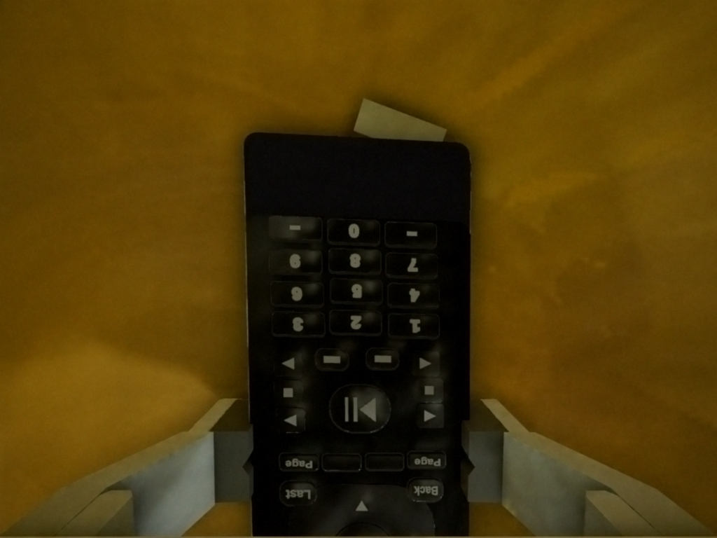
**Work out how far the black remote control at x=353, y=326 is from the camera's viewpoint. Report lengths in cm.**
6.4 cm.

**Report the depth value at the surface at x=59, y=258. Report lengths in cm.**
Around 7.4 cm.

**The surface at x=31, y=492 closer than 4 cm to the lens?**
No

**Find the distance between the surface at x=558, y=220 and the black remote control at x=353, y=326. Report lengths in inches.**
Roughly 2.5 in in a straight line.

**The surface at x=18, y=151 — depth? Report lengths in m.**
Around 0.064 m.

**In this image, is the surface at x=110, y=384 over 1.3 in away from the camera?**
Yes

